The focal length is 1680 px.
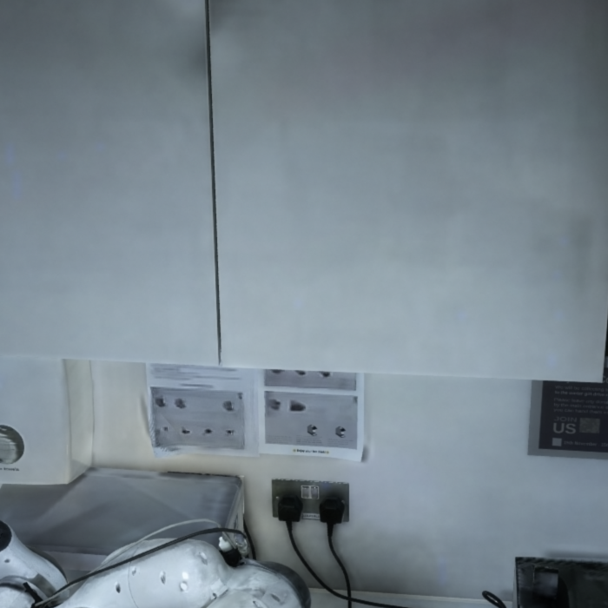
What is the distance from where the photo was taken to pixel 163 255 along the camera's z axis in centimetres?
261.6

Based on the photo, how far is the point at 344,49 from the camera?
2.428 m

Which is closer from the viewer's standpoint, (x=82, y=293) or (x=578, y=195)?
(x=578, y=195)

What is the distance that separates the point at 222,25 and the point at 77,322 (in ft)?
1.835

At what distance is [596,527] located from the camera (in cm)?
307.6

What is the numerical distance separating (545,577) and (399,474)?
1.407ft

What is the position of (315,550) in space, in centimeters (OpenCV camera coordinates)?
(2.2, 46.5, 317.5)

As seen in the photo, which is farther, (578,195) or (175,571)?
(578,195)

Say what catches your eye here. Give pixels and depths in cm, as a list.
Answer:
- black power plug (288, 505): 310.8 cm

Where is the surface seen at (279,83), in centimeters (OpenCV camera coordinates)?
(-3.6, -32.3, 246.3)

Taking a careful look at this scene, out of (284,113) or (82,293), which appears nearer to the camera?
(284,113)

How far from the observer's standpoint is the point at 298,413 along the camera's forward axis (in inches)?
119.90

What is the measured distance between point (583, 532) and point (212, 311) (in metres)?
0.886

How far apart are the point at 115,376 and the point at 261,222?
2.036ft

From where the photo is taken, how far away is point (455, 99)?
2.444m

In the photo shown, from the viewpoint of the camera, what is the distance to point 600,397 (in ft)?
9.687

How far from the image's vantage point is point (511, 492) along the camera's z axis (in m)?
3.064

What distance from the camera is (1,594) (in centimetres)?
242.4
